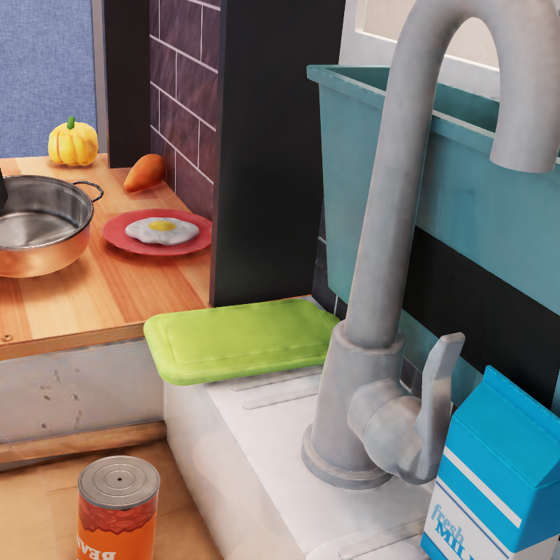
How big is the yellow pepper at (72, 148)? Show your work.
True size ≈ 4.9 cm
Edge pixels: (70, 165), (76, 122)
Size in the image = √((76 - 70)² + (165 - 122)²) = 43 px
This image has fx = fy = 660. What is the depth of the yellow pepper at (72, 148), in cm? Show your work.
Distance from the camera = focal length · true size / size in the image = 660 · 4.9 / 43 = 75.2 cm
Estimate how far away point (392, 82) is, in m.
0.25
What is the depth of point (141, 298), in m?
0.47
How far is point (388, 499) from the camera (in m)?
0.32
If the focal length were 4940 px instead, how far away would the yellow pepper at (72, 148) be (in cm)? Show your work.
Distance from the camera = focal length · true size / size in the image = 4940 · 4.9 / 43 = 562.9 cm
